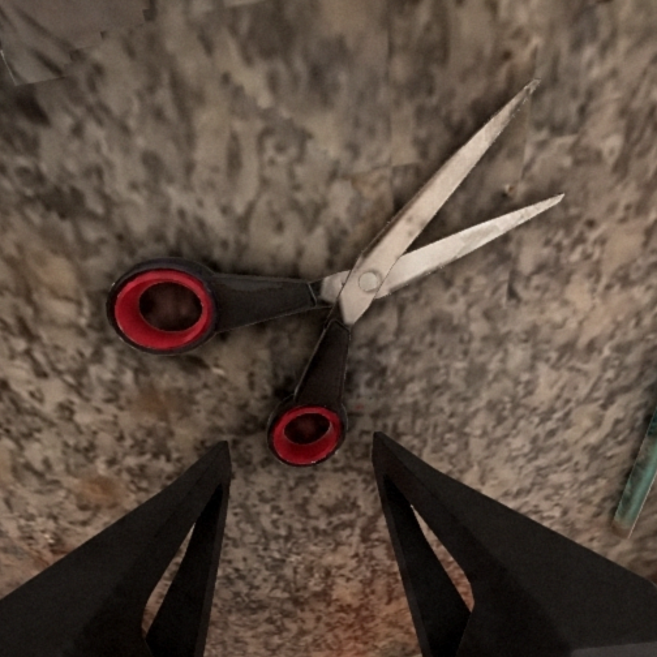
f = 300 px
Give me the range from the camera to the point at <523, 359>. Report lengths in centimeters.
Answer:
About 11.9 cm.
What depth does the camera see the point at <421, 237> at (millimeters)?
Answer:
Somewhere near 98 mm.
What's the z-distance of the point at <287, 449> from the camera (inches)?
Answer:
Close to 4.4 in.
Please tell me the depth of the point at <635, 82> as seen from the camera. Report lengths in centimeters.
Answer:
About 9.1 cm from the camera.
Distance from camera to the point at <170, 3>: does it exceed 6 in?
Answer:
No.
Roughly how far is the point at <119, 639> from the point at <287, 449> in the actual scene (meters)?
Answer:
Around 0.074 m.
